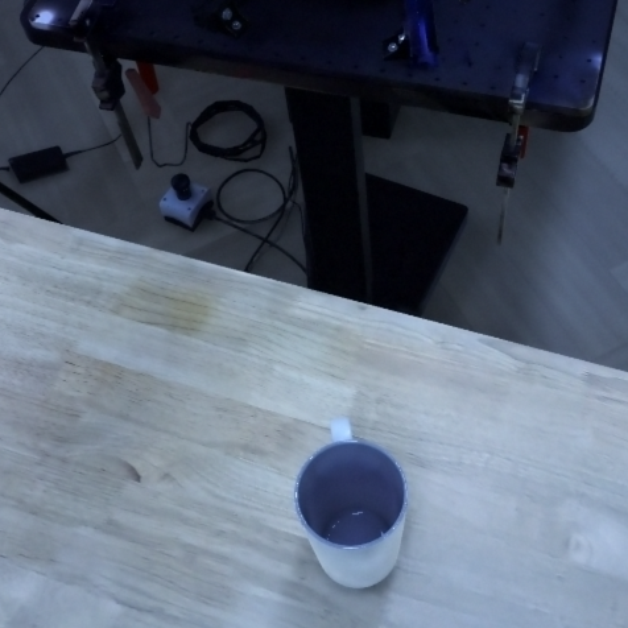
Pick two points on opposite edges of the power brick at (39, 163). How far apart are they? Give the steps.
Physical size ≈ 10.5 cm
Edges: (14, 171), (64, 157)
Size in the image = √((64 − 14)² + (171 − 157)²) = 52 px
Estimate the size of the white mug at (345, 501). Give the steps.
Physical size ≈ 9.1 cm
Edges: (299, 473), (401, 536)
Size in the image = √((401 − 299)² + (536 − 473)²) = 120 px
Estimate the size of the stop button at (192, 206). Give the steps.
Physical size ≈ 10.2 cm
Edges: (166, 192), (212, 217)
Size in the image = √((212 − 166)² + (217 − 192)²) = 52 px
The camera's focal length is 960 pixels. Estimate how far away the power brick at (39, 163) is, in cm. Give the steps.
Depth = focal length × physical size / size in the image = 960 × 10.5 / 52 = 193.8 cm
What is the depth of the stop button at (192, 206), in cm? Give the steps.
Depth = focal length × physical size / size in the image = 960 × 10.2 / 52 = 188.3 cm
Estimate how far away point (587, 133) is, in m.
1.964
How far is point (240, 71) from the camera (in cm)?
108.5
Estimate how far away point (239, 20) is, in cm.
108.9
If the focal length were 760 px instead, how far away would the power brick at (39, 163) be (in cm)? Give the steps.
Depth = focal length × physical size / size in the image = 760 × 10.5 / 52 = 153.5 cm
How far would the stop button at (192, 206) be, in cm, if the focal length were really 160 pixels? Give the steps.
Depth = focal length × physical size / size in the image = 160 × 10.2 / 52 = 31.4 cm
